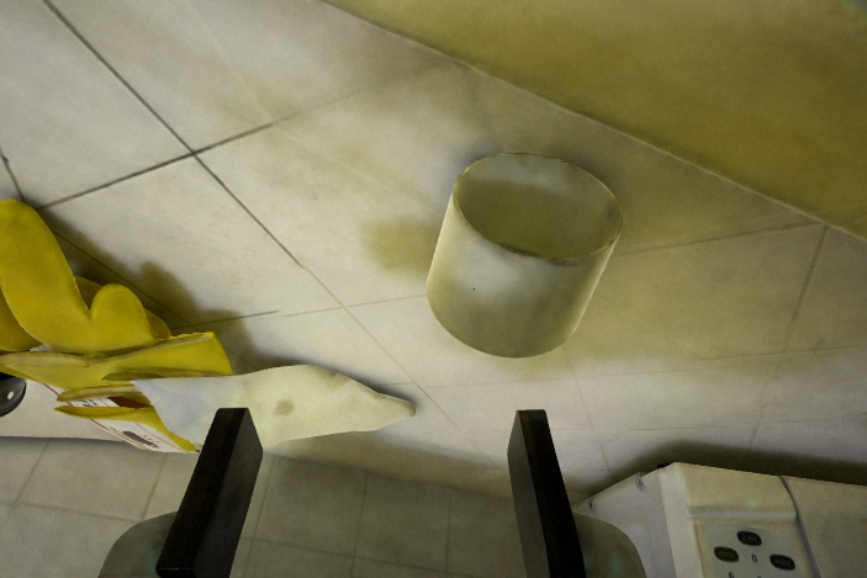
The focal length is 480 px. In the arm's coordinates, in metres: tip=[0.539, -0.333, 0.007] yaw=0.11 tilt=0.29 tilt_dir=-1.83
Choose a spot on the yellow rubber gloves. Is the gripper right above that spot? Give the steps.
Yellow rubber gloves: at (98, 343)
Where the gripper would land: (415, 172)
Error right in the picture ≈ -0.160 m
Error up in the picture ≈ -0.095 m
Picture right, in the arm's axes = (cos(yaw), sin(yaw)) = (cos(0.11), sin(0.11)) = (0.994, 0.110)
Picture up, in the arm's axes = (-sin(yaw), cos(yaw)) = (-0.110, 0.994)
Move = error right · picture right + error up · picture up = -0.160 · (0.994, 0.110) + (-0.095) · (-0.110, 0.994) = (-0.149, -0.112) m
Goal = tip + move = (0.539, -0.333) + (-0.149, -0.112) = (0.390, -0.445) m
Length of the move = √((-0.149)² + (-0.112)²) = 0.186 m
Lined up (within 0.02 m)? 0.186 ≥ 0.02, so no
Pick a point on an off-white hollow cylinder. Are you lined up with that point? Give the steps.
Off-white hollow cylinder: at (513, 242)
Where the gripper would land: (415, 172)
Error right in the picture ≈ 0.043 m
Error up in the picture ≈ -0.034 m
Picture right, in the arm's axes = (cos(yaw), sin(yaw)) = (cos(0.11), sin(0.11)) = (0.994, 0.110)
Picture up, in the arm's axes = (-sin(yaw), cos(yaw)) = (-0.110, 0.994)
Move = error right · picture right + error up · picture up = 0.043 · (0.994, 0.110) + (-0.034) · (-0.110, 0.994) = (0.046, -0.029) m
Goal = tip + move = (0.539, -0.333) + (0.046, -0.029) = (0.585, -0.362) m
Length of the move = √(0.046² + (-0.029)²) = 0.054 m
Lined up (within 0.02 m)? 0.054 ≥ 0.02, so no
